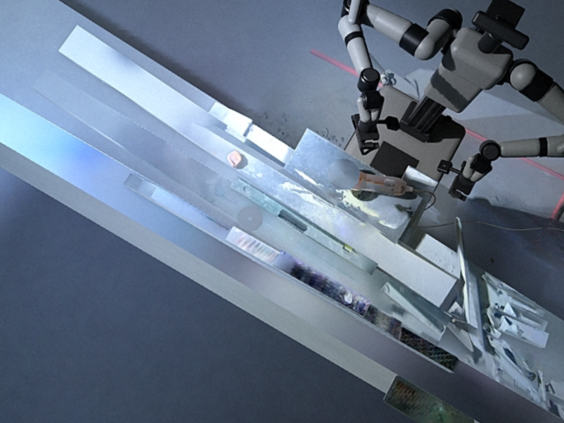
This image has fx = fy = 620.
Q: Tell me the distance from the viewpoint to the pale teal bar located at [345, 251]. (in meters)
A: 2.29 m
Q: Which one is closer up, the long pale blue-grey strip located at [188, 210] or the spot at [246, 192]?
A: the long pale blue-grey strip located at [188, 210]
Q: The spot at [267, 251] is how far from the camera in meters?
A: 1.91 m
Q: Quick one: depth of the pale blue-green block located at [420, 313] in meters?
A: 2.26 m
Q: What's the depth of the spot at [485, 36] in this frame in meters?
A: 1.96 m
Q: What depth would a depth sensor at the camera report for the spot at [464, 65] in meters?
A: 2.05 m
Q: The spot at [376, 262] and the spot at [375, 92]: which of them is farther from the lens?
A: the spot at [376, 262]
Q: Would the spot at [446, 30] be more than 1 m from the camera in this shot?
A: yes
